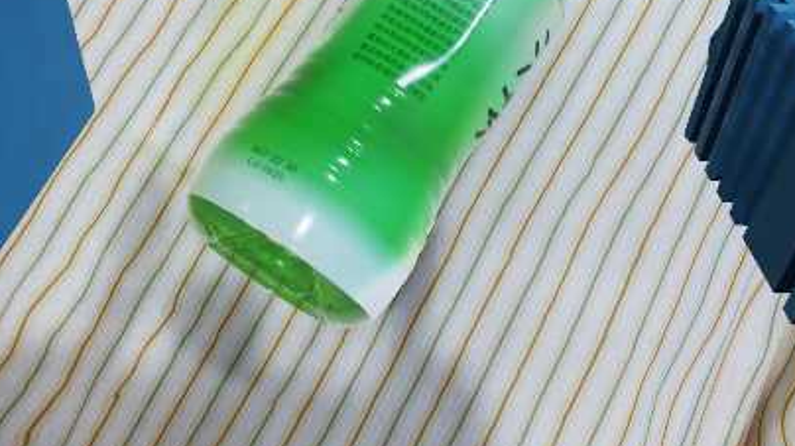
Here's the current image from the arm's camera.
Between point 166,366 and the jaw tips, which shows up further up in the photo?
the jaw tips
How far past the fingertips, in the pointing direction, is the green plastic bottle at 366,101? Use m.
0.087
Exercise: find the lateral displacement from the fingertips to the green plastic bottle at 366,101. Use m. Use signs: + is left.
0.007
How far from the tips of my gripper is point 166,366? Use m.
0.180
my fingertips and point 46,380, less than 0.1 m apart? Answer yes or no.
no
